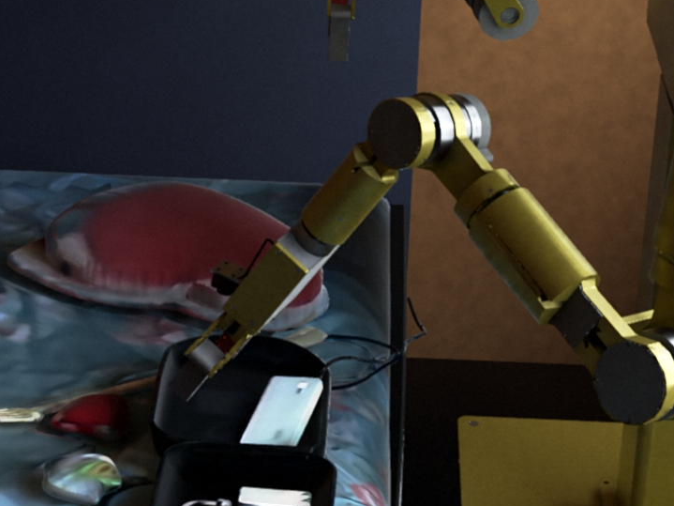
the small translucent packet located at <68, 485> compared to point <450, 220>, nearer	The small translucent packet located at <68, 485>
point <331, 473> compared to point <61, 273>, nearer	Point <331, 473>
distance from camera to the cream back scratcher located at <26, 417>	2.44 m
